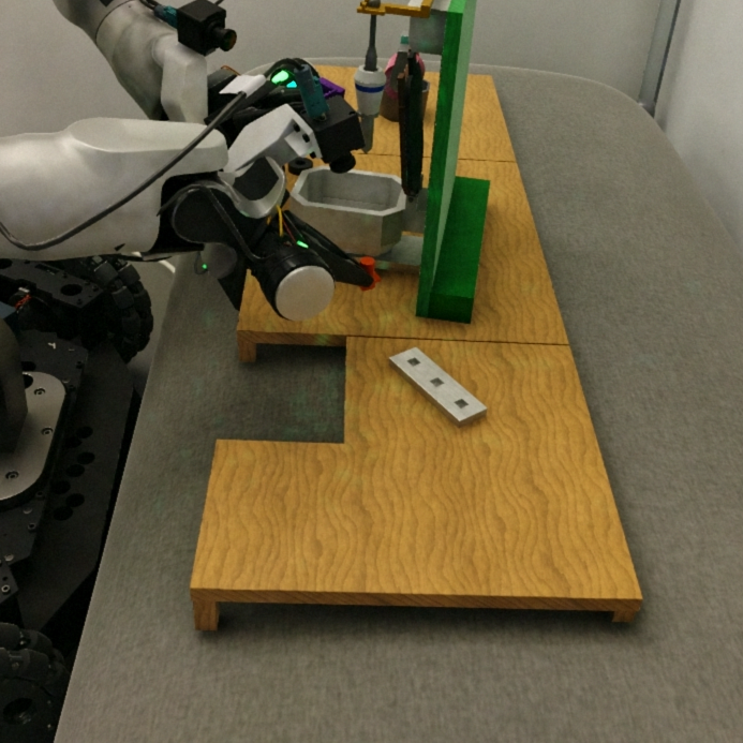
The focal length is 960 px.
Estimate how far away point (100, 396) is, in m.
1.031
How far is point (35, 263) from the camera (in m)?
1.108
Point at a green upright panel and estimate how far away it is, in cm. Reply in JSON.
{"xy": [447, 292], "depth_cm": 71.2}
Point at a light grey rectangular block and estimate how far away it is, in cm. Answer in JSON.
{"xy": [469, 409], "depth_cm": 63.1}
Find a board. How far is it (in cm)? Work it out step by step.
Location: (369, 520)
Edges: (208, 485), (607, 476)
Size in pixels = √((607 − 208)² + (485 − 476)²) = 399 px
Physical size ≈ 24.6 cm
Depth = focal length × physical size ÷ size in pixels = 960 × 24.6 ÷ 399 = 59.2 cm
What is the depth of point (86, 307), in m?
1.054
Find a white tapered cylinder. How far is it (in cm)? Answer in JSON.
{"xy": [366, 99], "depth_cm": 64.1}
